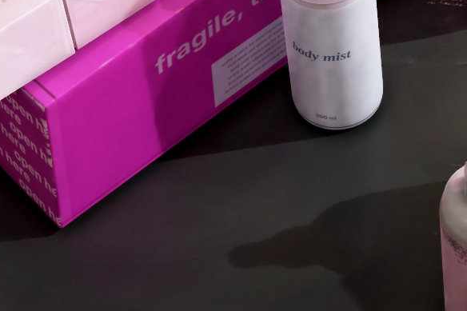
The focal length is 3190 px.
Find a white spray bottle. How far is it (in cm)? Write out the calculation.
Pixel: (336, 57)
Edges: (287, 54), (379, 43)
Span in the image = √((379 - 287)² + (54 - 43)²) = 93 px
Physical span ≈ 5.2 cm
Distance = focal length · physical span / span in the image = 3190 · 5.2 / 93 = 178.4 cm
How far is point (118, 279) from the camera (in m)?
1.771
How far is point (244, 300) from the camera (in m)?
1.752
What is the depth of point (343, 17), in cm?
172.3
